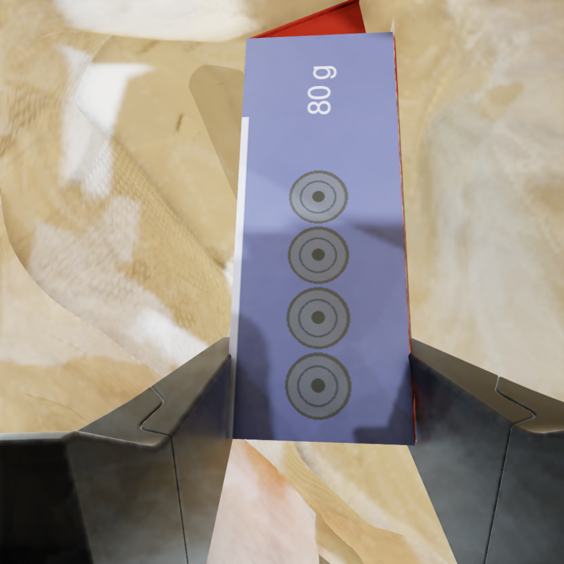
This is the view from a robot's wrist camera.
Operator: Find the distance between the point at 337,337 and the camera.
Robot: Around 9.1 cm
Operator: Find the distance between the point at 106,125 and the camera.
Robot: Around 22.1 cm
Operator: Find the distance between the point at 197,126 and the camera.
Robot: Around 25.6 cm
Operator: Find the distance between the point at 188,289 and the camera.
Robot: Around 26.0 cm
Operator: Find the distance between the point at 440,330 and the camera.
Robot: Around 19.9 cm
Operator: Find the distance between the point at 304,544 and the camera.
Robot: Around 13.4 cm
